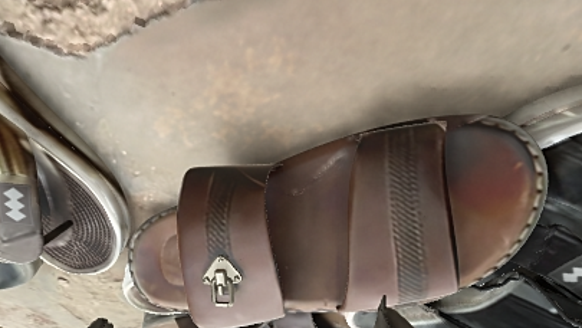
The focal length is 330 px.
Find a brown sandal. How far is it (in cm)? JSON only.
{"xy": [288, 230], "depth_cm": 23.9}
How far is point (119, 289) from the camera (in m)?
0.396
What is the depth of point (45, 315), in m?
0.445
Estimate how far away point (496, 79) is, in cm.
21.2
